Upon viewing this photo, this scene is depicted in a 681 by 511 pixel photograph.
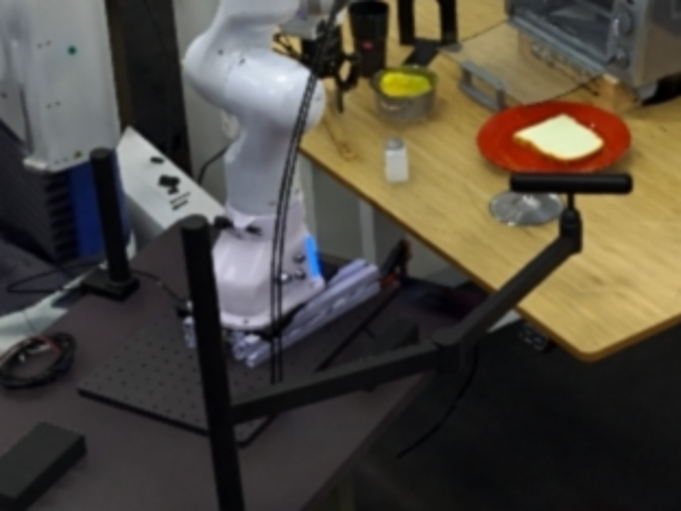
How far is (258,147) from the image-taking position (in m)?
2.747

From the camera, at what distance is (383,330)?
9.365ft

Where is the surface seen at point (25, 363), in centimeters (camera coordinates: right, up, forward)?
(-48.5, -16.6, 291.1)

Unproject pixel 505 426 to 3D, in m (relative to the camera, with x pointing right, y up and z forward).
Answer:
(0.342, -0.355, 3.893)

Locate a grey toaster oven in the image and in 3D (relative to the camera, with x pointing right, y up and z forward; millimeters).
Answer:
(594,9), at (462, 446, 3425)

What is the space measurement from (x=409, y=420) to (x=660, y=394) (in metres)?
0.534

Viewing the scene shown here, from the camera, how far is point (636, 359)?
406.9 centimetres

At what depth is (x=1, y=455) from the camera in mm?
2719

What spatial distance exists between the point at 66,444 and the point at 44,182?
120.7 centimetres

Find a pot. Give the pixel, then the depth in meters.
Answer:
(422, 108), 3.273 meters

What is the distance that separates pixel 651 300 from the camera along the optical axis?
9.093 ft

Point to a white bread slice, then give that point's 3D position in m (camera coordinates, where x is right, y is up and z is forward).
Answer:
[575,147], at (0.390, 0.180, 3.128)

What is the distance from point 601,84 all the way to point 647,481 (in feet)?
2.908

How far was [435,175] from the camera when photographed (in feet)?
10.251

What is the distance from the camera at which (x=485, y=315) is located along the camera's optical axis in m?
2.539

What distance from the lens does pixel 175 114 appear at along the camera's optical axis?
518.1 centimetres
